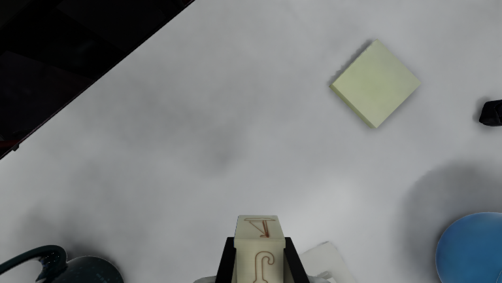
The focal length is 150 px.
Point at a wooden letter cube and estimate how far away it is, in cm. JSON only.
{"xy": [253, 241], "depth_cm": 8.6}
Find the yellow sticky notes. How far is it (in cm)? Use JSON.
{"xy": [378, 95], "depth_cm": 18.5}
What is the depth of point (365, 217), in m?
0.197
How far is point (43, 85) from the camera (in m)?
0.961
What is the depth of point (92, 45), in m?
0.313
